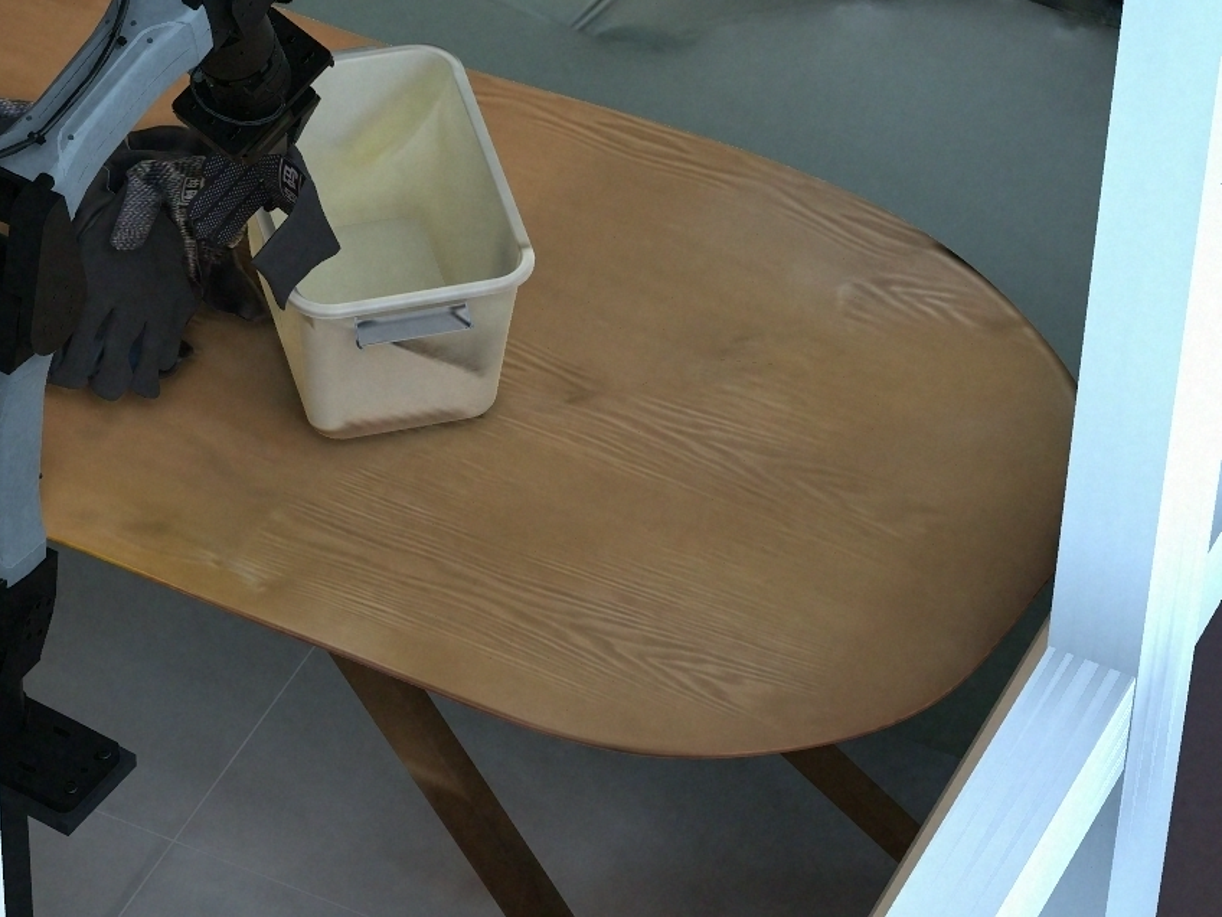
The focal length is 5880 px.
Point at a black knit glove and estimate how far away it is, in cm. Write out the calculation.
Location: (288, 257)
Edge pixels: (207, 157), (320, 262)
Size in the image = √((320 − 207)² + (262 − 157)²) = 154 px
True size ≈ 11.5 cm
Depth = focal length × true size ÷ size in the image = 5880 × 11.5 ÷ 154 = 439.1 cm
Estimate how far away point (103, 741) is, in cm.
408.0
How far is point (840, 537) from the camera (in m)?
4.259
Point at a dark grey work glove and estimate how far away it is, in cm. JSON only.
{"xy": [128, 281], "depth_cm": 435.5}
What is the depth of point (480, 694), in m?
4.139
